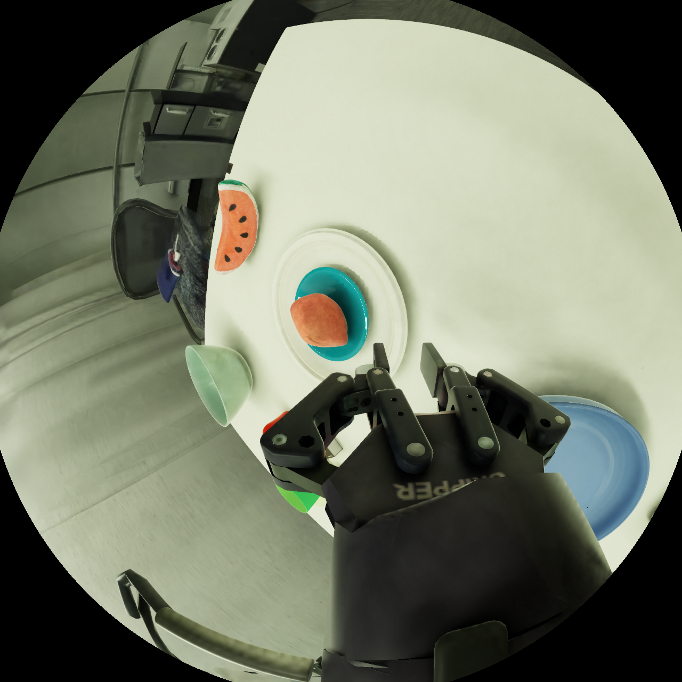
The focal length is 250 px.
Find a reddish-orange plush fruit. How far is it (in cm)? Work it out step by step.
Position in the image: (322, 315)
Endpoints: (309, 294), (329, 346)
Size in pixels = √((329 - 309)² + (346 - 294)²) = 56 px
Physical size ≈ 5.1 cm
Distance = focal length · physical size / size in pixels = 250 · 5.1 / 56 = 22.8 cm
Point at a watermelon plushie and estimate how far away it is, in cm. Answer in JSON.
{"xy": [235, 245], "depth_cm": 28.1}
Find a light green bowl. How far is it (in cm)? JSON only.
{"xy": [223, 399], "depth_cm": 35.5}
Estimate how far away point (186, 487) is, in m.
0.655
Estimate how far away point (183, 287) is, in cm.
84.6
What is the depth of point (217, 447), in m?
0.817
